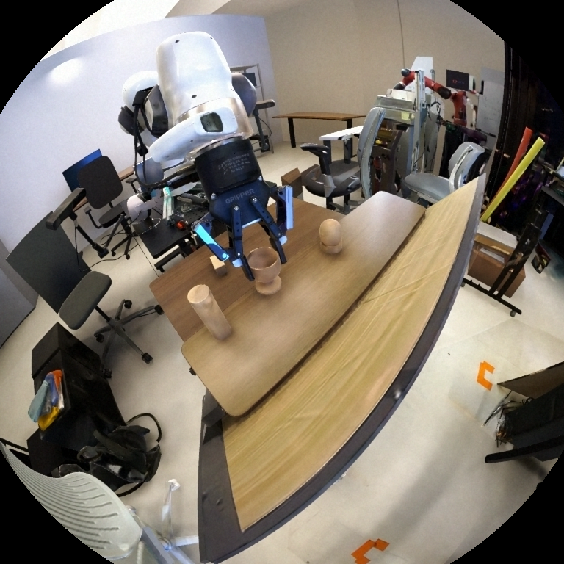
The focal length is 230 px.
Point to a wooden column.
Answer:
(213, 313)

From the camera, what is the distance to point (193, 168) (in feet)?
0.765

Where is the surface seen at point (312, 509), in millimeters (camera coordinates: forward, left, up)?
(606, -129, -965)

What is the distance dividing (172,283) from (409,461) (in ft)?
3.932

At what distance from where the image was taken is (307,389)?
219 mm

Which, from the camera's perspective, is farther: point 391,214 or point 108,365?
point 108,365

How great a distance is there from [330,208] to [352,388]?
6.758 ft

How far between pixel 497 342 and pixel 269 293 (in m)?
1.535

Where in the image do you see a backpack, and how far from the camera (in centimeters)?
[123, 454], 57.5 centimeters

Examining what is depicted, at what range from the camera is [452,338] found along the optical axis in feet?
3.392

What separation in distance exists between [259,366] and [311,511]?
93.2 cm

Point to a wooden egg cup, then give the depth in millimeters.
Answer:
(268, 270), 295 millimeters

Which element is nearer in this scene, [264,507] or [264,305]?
[264,507]

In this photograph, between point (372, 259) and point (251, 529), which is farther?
point (372, 259)

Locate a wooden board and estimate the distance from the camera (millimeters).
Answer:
(275,485), 111 millimeters

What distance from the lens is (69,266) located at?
3.497 feet

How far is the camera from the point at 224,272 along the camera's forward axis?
603mm

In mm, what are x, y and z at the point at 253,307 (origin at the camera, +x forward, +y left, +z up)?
(348, 44, -39)

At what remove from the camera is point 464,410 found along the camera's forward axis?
0.750 m

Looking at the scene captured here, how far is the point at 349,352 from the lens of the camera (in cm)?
22.7

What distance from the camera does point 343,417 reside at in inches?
5.59
